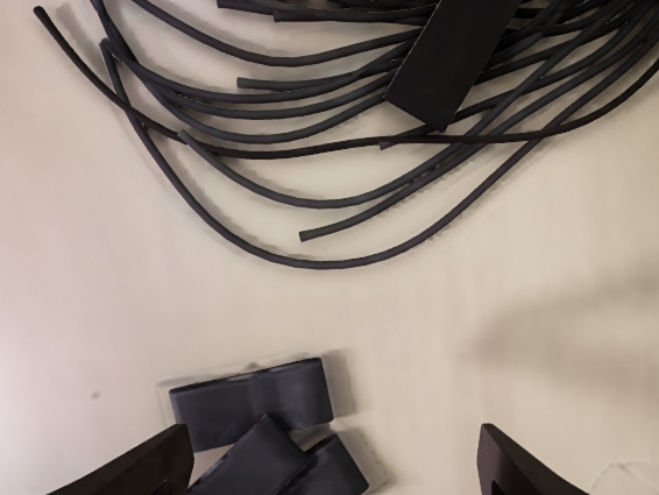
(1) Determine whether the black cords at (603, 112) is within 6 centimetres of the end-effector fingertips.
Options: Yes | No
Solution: No
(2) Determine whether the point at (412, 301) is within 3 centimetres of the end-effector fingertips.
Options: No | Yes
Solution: No
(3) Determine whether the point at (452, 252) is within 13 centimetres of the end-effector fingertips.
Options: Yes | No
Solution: Yes
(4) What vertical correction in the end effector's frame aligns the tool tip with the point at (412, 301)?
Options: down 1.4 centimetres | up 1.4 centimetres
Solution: up 1.4 centimetres
